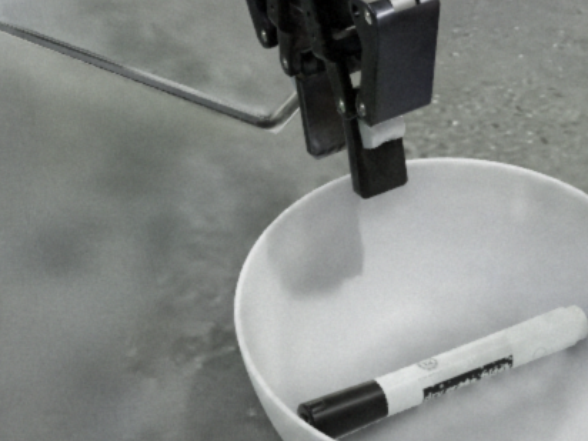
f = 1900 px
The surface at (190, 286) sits 84.6 centimetres from the camera.
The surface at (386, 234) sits 81.5 centimetres from the camera.
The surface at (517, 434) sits 77.0 centimetres from the camera.
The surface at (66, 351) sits 81.9 centimetres from the camera.
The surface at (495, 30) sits 97.7 centimetres from the camera.
